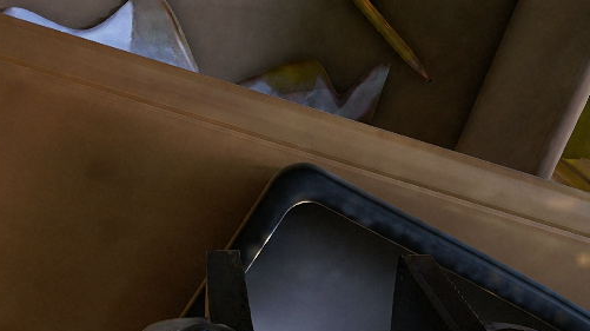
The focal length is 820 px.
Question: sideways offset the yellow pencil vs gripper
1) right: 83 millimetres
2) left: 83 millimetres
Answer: 1)

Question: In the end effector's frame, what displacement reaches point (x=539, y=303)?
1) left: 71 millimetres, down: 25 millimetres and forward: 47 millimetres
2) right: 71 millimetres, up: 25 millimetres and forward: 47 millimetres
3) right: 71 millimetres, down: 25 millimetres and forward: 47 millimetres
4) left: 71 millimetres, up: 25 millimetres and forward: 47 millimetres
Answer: 3)

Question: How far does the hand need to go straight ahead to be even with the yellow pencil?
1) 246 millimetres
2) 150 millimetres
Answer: 1)

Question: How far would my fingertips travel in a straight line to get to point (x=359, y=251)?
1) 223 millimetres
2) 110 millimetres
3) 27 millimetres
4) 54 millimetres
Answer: 2)

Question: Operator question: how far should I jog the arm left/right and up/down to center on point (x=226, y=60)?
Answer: Left: 6 millimetres and up: 10 millimetres

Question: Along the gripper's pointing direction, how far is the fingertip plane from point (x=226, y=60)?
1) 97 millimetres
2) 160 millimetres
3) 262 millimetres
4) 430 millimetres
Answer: 3)

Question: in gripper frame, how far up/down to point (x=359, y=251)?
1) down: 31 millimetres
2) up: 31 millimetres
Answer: 1)

